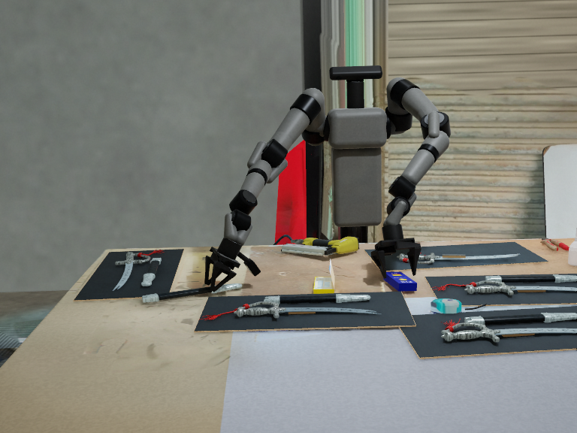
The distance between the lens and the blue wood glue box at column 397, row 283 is 6 feet.
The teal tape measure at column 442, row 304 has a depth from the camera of 6 feet.
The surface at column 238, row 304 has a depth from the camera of 6 feet.
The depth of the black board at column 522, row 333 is 5 feet.
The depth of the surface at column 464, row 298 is 6 feet.
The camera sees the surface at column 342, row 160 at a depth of 8 feet.
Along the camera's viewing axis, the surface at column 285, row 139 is 7 feet out.
